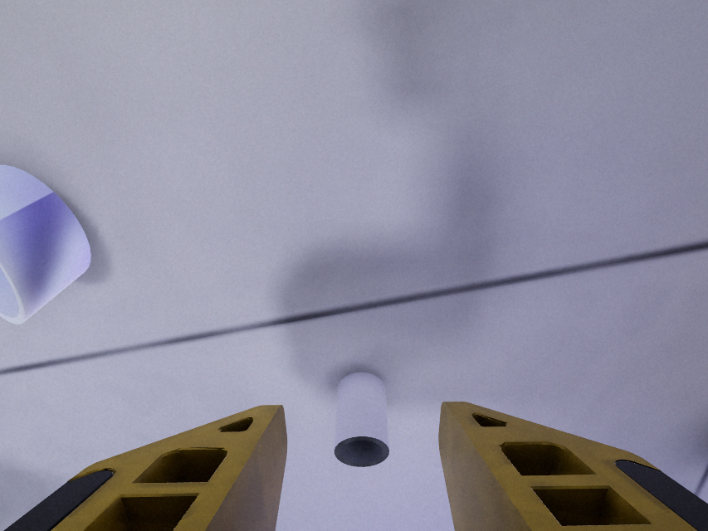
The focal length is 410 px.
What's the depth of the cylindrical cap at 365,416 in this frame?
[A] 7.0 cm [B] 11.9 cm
B
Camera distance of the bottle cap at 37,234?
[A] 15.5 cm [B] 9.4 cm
B
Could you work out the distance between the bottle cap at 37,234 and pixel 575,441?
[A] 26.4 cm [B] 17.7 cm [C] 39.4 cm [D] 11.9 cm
D
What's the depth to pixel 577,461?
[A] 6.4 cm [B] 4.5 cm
A
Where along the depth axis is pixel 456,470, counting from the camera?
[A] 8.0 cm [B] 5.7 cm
A
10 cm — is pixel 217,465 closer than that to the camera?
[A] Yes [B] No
A
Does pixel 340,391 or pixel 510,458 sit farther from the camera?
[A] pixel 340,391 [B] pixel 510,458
A
